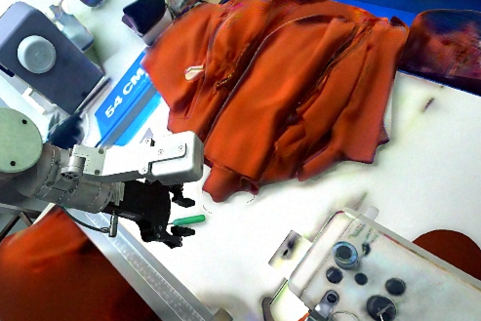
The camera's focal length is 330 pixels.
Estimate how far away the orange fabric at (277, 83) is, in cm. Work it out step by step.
True size ≈ 28.9 cm
Opposite edges: (225, 168), (321, 13)
Size in the image = √((321 − 225)² + (168 − 13)²) = 182 px
Depth = focal length × true size ÷ size in the image = 330 × 28.9 ÷ 182 = 52.4 cm
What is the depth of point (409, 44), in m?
0.546
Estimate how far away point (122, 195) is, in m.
0.391
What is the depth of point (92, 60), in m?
0.854
